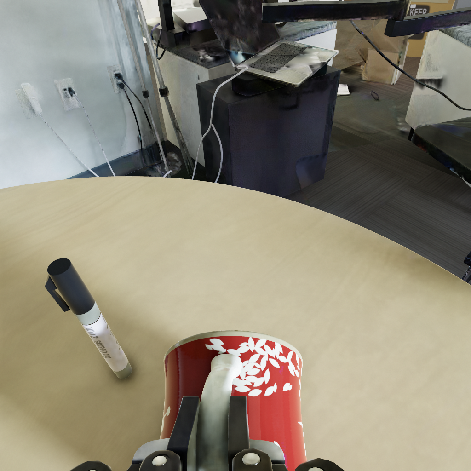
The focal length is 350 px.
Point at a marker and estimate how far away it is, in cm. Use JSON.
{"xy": [117, 359], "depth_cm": 27.0}
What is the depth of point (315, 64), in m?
1.23
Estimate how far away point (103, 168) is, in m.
1.72
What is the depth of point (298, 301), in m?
0.34
